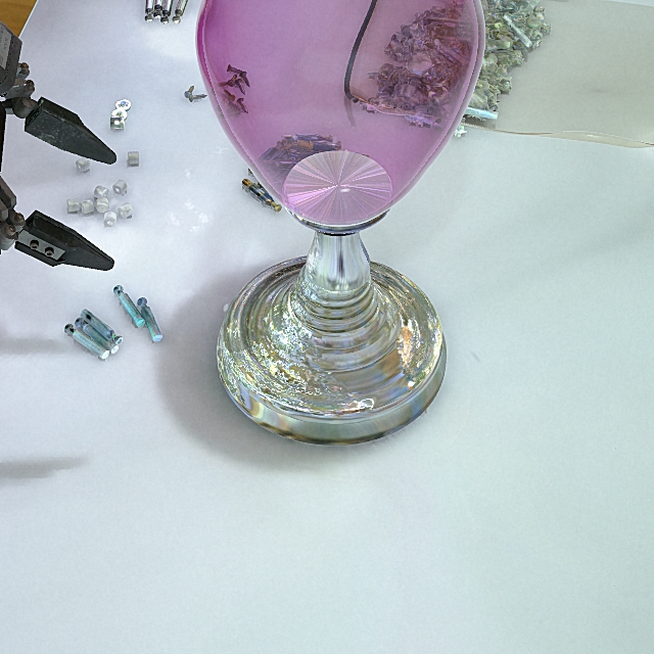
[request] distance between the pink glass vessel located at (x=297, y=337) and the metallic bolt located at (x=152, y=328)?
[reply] 11.8 cm.
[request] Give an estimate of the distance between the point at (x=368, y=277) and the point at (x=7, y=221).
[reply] 26.9 cm.
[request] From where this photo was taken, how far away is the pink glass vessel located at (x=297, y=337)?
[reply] 119.1 cm.
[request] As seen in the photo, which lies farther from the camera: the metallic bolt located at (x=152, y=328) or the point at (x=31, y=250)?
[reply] The metallic bolt located at (x=152, y=328).
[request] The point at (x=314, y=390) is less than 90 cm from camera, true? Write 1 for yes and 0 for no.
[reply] 0
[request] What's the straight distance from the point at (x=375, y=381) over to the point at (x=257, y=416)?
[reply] 8.3 cm.
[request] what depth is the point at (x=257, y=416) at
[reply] 119.7 cm.
